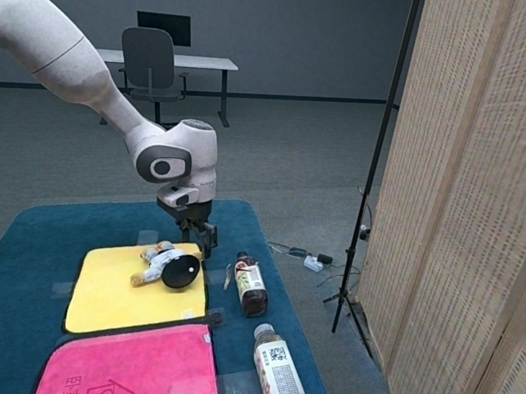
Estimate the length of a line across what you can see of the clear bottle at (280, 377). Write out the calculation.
Actual size ≈ 7.2 cm
Endpoints: (260, 383), (297, 373)
Apparent size = √((297 - 260)² + (383 - 373)²) = 38 px
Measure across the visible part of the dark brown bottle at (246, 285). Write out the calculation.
Actual size ≈ 6.6 cm
Endpoints: (237, 288), (263, 282)
Apparent size = √((263 - 237)² + (288 - 282)²) = 27 px
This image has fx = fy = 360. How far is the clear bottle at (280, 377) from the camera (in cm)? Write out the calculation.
Distance = focal length · actual size / apparent size = 360 · 7.2 / 38 = 68.2 cm
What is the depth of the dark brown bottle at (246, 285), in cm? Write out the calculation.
Distance = focal length · actual size / apparent size = 360 · 6.6 / 27 = 88.0 cm
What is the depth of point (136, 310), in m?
0.79
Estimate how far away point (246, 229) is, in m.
1.14
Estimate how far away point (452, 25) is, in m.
1.20
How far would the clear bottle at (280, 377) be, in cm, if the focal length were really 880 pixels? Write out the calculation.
Distance = focal length · actual size / apparent size = 880 · 7.2 / 38 = 166.7 cm
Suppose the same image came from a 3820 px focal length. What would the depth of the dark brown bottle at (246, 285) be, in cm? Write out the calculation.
Distance = focal length · actual size / apparent size = 3820 · 6.6 / 27 = 933.8 cm
